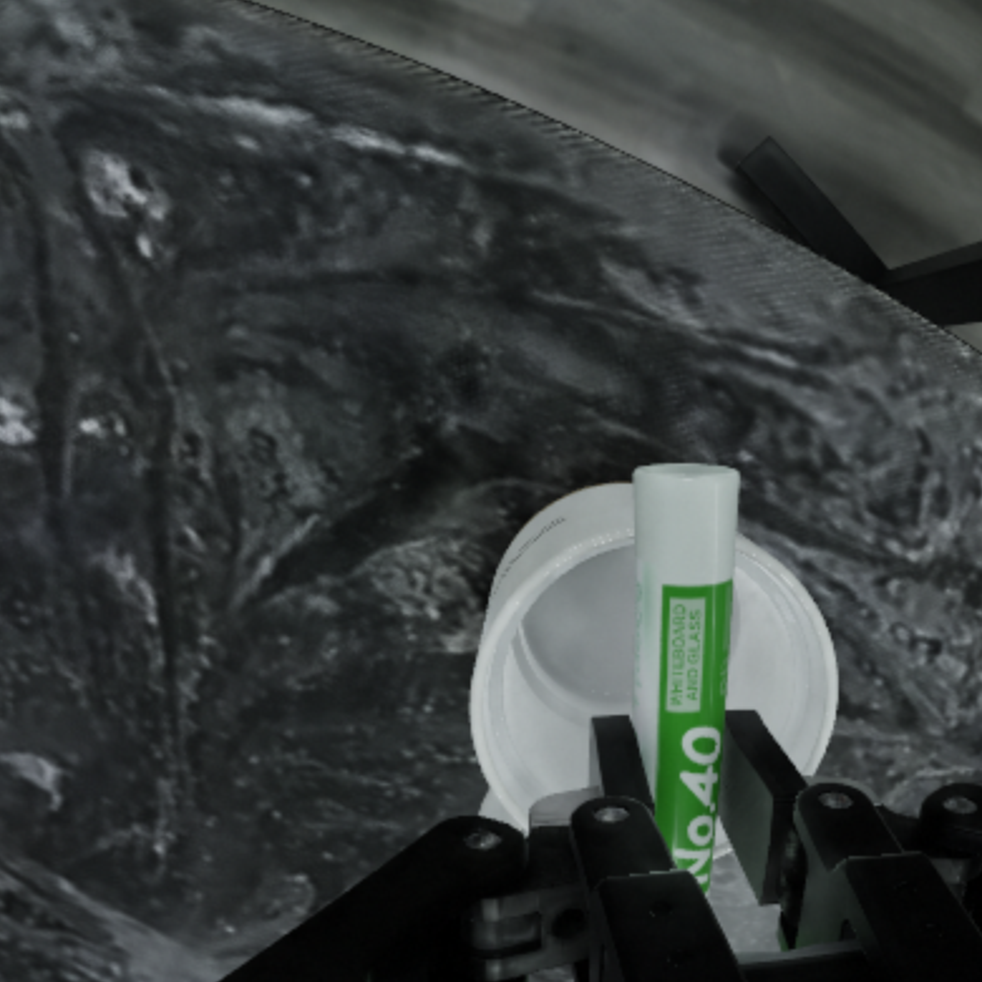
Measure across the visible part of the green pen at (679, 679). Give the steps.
Real size ≈ 1.6 cm
Edge pixels: (635, 679), (727, 679)
Size in pixels = 727 - 635 = 92 px
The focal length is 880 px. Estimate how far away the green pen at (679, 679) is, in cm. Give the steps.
Distance from the camera = focal length · real size / size in pixels = 880 · 1.6 / 92 = 15.3 cm
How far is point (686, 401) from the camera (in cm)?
29.7
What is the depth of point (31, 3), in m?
0.282
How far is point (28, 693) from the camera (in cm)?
32.3
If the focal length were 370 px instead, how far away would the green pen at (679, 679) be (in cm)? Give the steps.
Distance from the camera = focal length · real size / size in pixels = 370 · 1.6 / 92 = 6.4 cm
